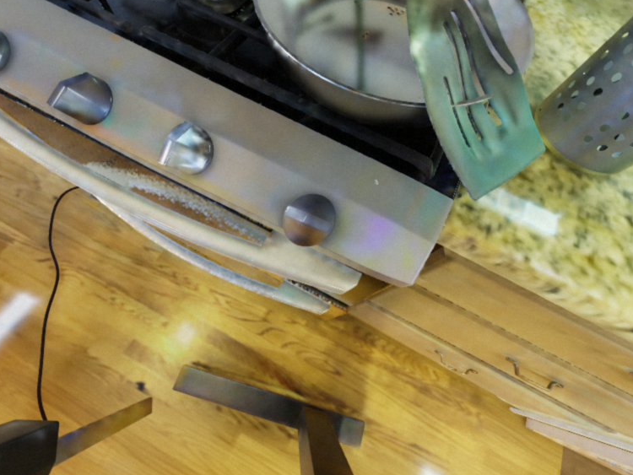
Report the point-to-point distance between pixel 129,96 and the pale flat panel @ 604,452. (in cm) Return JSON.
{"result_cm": 138.7}
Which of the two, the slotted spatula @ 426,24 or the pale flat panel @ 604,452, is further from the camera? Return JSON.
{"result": "pale flat panel"}
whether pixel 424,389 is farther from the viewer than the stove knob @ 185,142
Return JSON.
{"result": true}
